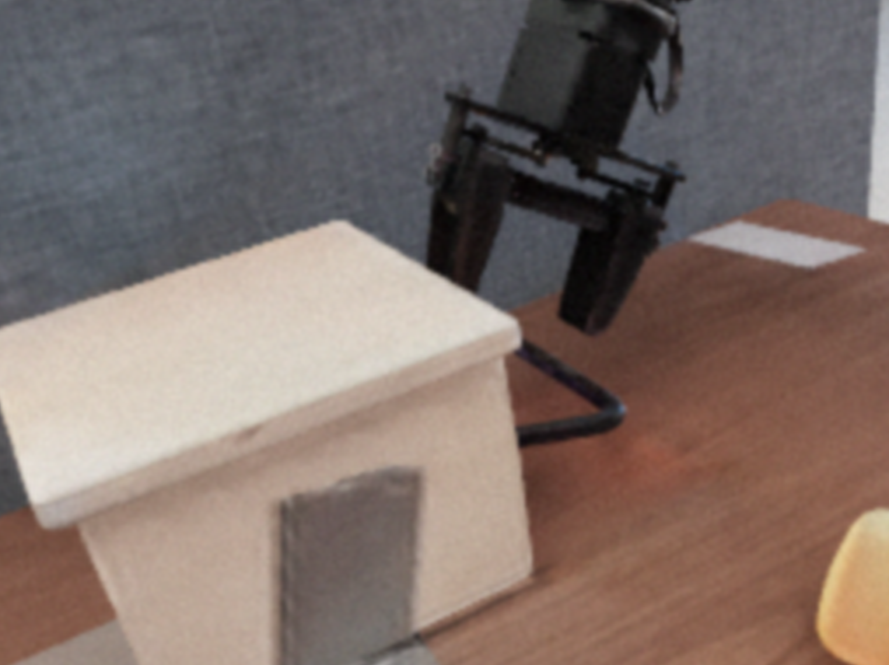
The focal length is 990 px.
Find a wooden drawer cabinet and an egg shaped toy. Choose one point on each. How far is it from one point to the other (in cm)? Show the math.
Wooden drawer cabinet: at (229, 428), depth ≈ 26.7 cm
Egg shaped toy: at (873, 635), depth ≈ 28.5 cm
Offset across the image ≈ 19.0 cm
Depth offset = 28.5 − 26.7 = 1.8 cm
Straight-line distance = √(offset across the image² + depth offset²) = √(19.0² + 1.8²) = 19.1 cm
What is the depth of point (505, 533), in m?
0.338
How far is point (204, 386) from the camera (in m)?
0.291
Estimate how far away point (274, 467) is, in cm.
28.3
